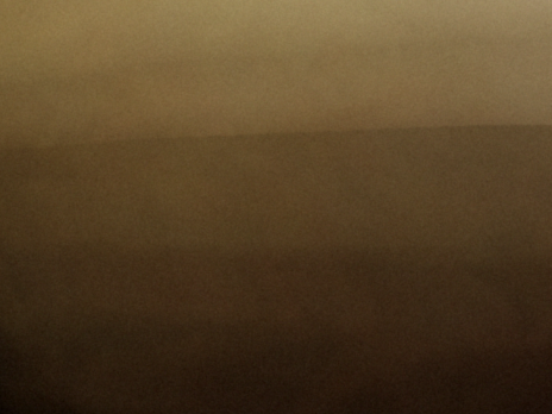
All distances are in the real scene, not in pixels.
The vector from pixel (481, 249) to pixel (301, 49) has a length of 1.0 centimetres.
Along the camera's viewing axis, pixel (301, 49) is 3.0 centimetres out.
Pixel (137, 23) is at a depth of 3.3 centimetres.
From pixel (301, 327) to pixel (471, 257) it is 0.7 centimetres.
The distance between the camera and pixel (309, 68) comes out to 3.0 centimetres.
